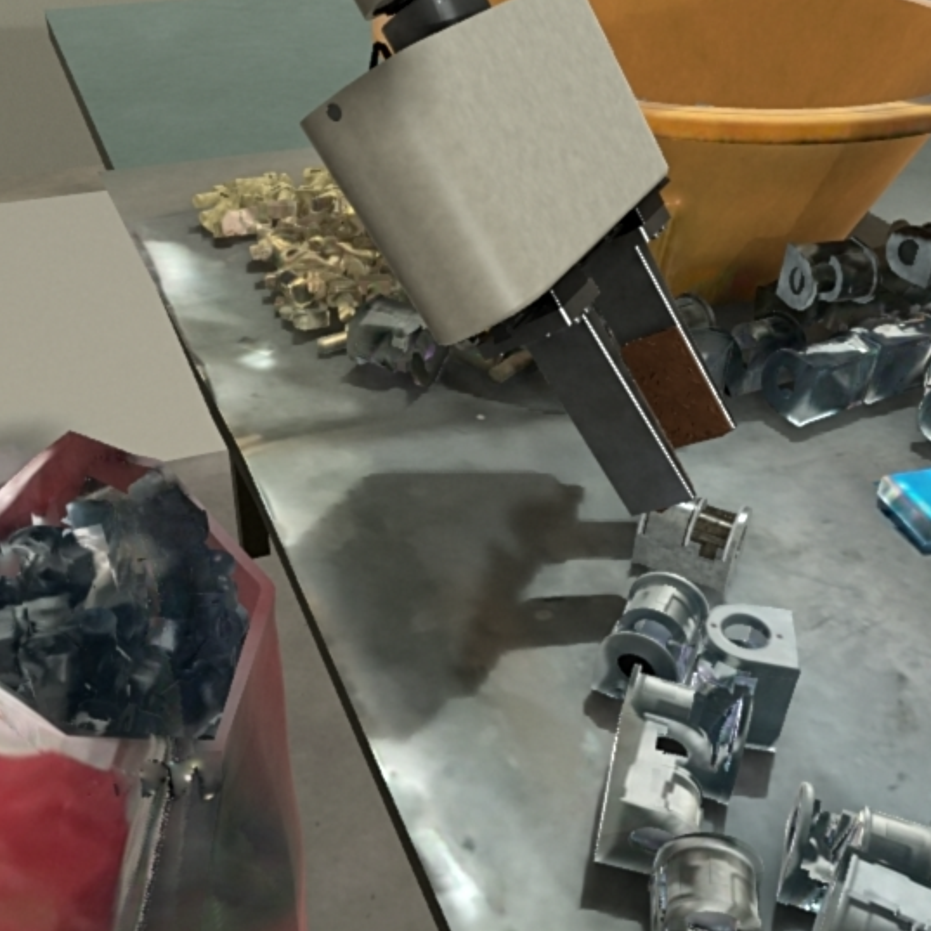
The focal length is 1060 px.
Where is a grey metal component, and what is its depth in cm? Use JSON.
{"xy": [390, 321], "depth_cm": 52.1}
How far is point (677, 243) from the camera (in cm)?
55.5
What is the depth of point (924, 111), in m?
0.483
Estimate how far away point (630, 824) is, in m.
0.298
